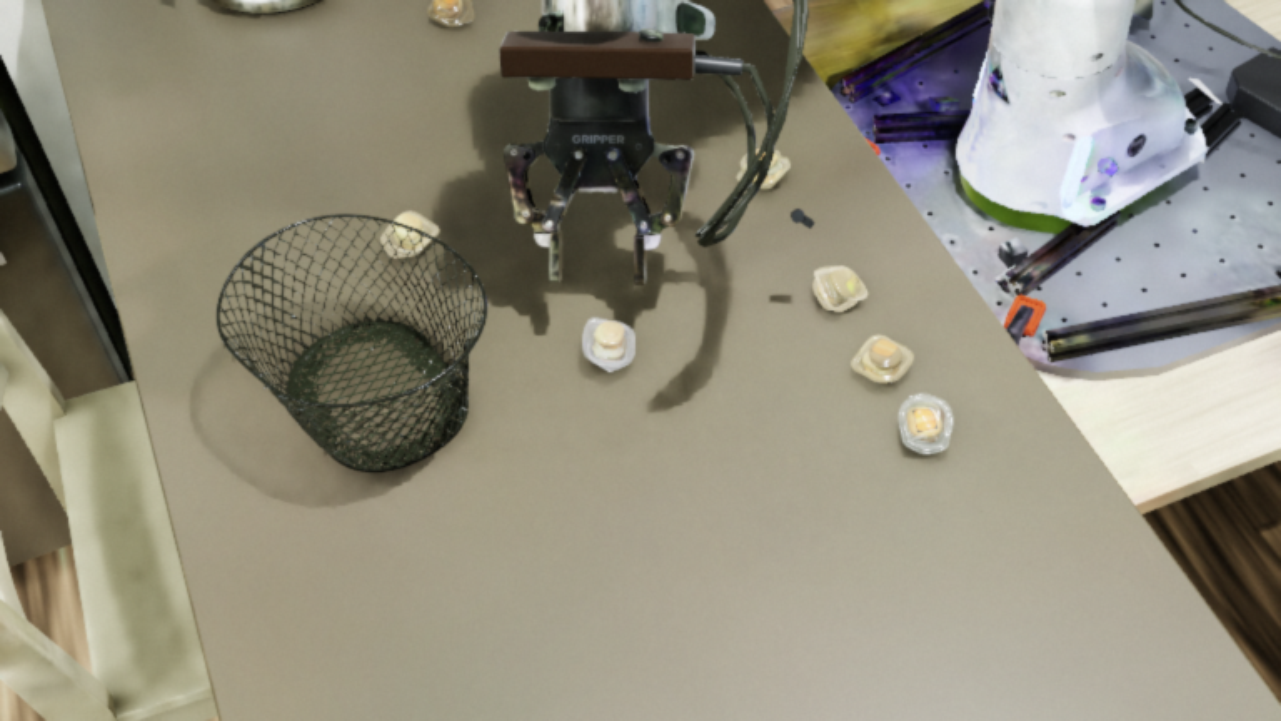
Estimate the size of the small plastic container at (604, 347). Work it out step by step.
Physical span ≈ 4.3 cm
Edge pixels: (583, 331), (633, 356)
Span in the image = √((633 - 583)² + (356 - 331)²) = 56 px
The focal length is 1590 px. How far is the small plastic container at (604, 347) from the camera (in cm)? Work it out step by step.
Depth = focal length · physical span / span in the image = 1590 · 4.3 / 56 = 122.1 cm
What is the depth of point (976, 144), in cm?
140.7
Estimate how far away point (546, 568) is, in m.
1.117
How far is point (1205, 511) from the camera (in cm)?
219.8
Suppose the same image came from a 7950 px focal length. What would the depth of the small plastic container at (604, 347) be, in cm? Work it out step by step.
Depth = focal length · physical span / span in the image = 7950 · 4.3 / 56 = 610.4 cm
